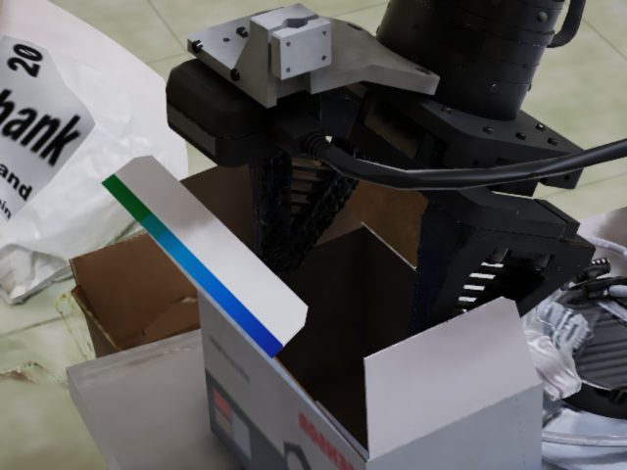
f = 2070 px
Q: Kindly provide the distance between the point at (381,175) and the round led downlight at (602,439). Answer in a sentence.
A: They're about 7.8 inches apart.
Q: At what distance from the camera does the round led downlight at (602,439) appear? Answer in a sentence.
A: I'd estimate 31.2 inches.
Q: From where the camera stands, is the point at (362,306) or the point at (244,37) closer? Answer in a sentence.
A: That's the point at (244,37).
